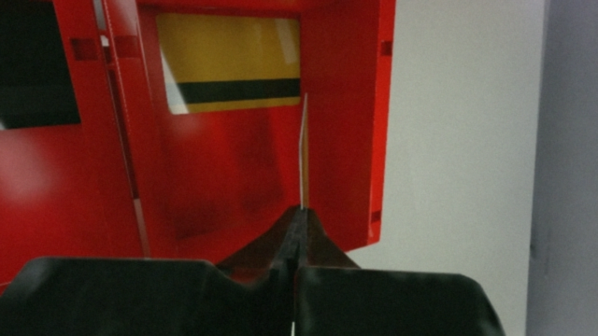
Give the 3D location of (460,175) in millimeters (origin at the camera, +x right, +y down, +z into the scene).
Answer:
(168, 8, 335)

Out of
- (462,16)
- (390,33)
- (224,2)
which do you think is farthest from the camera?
(462,16)

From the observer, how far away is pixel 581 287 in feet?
1.59

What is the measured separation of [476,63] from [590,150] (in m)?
0.24

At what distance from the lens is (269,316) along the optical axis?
71mm

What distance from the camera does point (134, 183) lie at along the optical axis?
193mm

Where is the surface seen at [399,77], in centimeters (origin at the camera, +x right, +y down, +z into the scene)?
(8.2, -7.3, 26.3)

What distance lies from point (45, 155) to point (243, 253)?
14.2 centimetres

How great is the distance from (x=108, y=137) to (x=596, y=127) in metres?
0.51

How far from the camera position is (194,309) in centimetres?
3.3

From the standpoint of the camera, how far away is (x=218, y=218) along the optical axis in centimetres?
22.1

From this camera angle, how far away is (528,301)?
1.935 feet

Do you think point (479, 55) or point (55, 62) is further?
point (479, 55)

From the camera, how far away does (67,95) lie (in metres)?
0.16

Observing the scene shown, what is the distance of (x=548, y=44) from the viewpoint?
0.40m

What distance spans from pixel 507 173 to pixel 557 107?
0.13 m

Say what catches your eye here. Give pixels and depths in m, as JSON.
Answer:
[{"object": "card", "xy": [301, 160], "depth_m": 0.123}]

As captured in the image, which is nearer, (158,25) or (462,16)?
(158,25)
